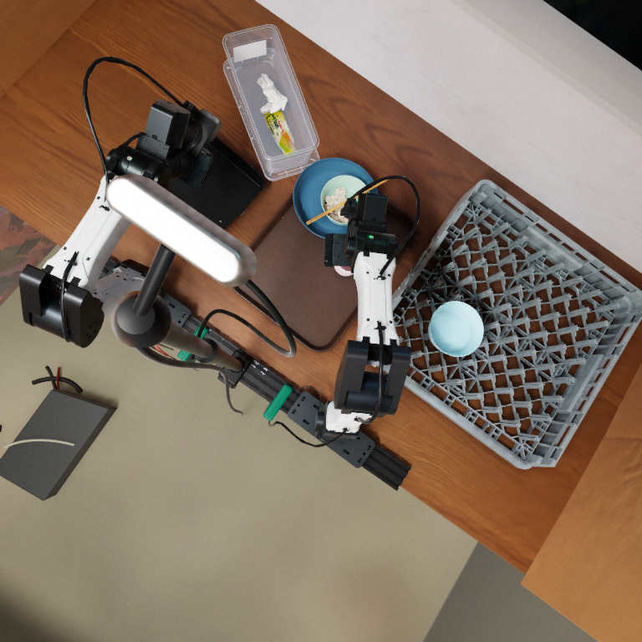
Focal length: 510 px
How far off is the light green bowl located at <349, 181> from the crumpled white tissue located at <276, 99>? 0.9 ft
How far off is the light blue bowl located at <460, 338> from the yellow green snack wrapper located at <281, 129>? 2.2 ft
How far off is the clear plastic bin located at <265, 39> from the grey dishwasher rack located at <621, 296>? 3.5 ft
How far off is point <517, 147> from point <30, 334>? 5.6 ft
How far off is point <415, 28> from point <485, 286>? 2.0 ft
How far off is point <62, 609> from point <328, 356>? 4.5 ft
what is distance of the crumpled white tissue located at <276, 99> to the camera 4.0 ft
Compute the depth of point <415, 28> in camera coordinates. 3.5 ft
